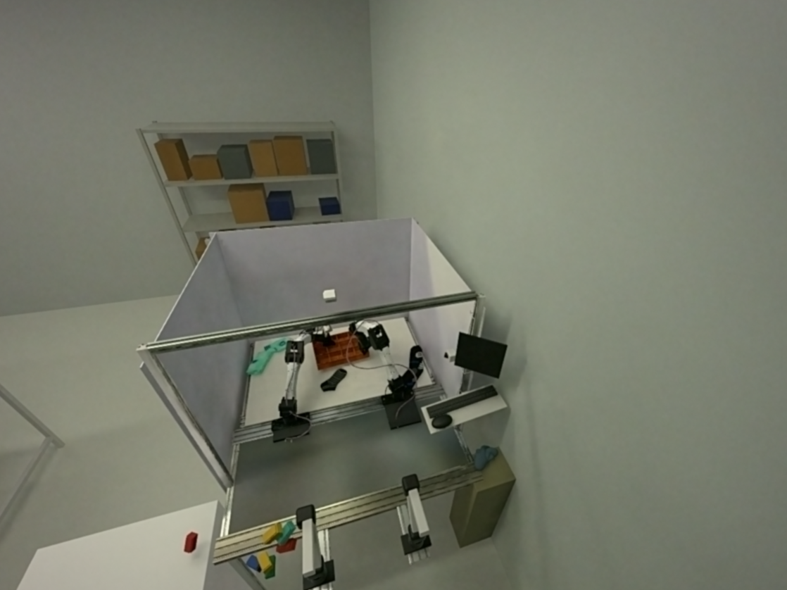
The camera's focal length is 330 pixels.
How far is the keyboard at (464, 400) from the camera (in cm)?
163.1
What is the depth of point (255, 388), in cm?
200.7
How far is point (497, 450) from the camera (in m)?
1.720
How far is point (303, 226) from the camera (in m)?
1.992
